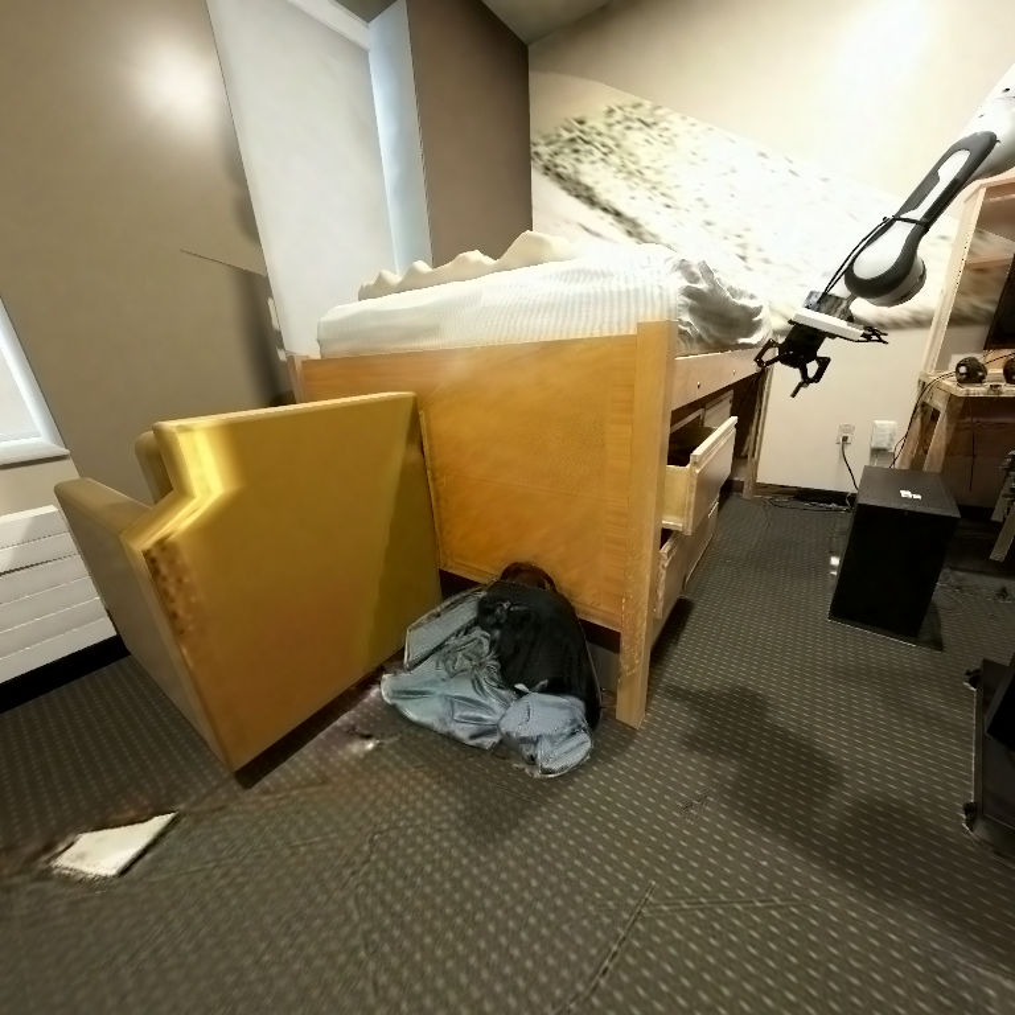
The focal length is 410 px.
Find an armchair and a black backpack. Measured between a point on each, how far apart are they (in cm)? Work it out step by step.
Armchair: at (335, 533), depth ≈ 103.9 cm
Black backpack: at (554, 649), depth ≈ 110.8 cm
Offset in the image plane ≈ 65.3 cm
Depth offset = 110.8 - 103.9 = 6.9 cm
Total distance = sqrt(offset in the image plane^2 + depth offset^2) = sqrt(65.3^2 + 6.9^2) = 65.7 cm
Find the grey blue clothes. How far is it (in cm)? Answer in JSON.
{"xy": [480, 703], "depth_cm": 112.6}
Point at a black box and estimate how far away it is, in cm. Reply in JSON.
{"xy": [892, 579], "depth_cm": 133.6}
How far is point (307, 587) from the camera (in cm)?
99.9
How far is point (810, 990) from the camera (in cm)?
64.5
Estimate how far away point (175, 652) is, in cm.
83.6
